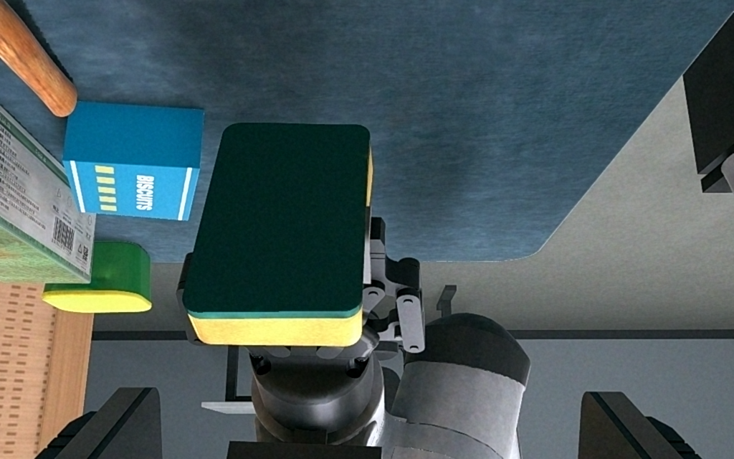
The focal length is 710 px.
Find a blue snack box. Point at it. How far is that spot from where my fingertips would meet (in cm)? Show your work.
Where the fingertips would meet: at (370, 421), depth: about 15.1 cm
Blue snack box: at (126, 166), depth: about 56.7 cm
Ahead = object depth - fingertip depth = 56.7 - 15.1 = 41.6 cm
Right of the fingertips: about -19.2 cm
Down from the fingertips: about -9.1 cm
Straight-line distance = sqrt(ahead^2 + right^2 + down^2) = sqrt(41.6^2 + (-19.2)^2 + (-9.1)^2) = 46.7 cm
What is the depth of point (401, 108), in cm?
58.8
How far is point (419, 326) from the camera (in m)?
0.387
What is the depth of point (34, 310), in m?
1.170
